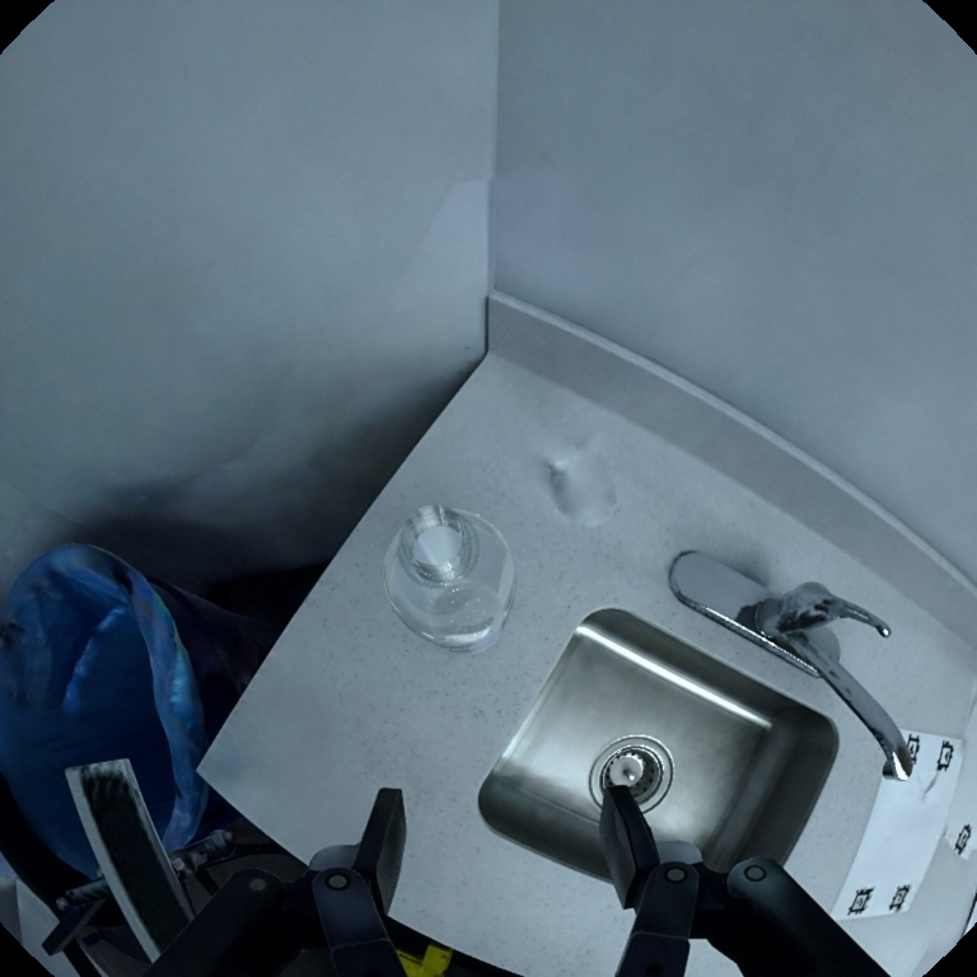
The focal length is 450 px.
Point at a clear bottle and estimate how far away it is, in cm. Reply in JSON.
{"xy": [435, 579], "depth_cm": 17.4}
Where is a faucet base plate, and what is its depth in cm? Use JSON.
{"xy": [721, 594], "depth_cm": 42.3}
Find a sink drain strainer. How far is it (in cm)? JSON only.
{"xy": [623, 766], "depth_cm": 52.4}
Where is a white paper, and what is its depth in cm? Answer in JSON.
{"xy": [921, 748], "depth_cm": 33.6}
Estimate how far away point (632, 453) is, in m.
0.505
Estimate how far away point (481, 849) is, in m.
0.339
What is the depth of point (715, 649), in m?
0.416
